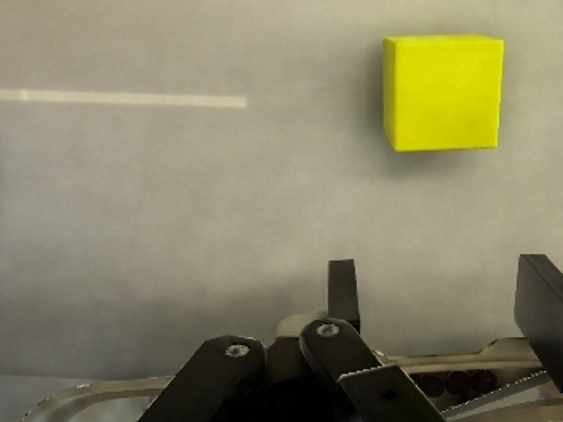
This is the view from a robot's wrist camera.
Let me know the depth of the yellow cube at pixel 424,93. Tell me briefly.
0.148 meters from the camera.
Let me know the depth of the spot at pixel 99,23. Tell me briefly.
0.175 meters from the camera.
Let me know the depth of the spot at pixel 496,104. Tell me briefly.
0.148 meters from the camera.
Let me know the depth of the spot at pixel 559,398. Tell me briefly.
0.200 meters from the camera.
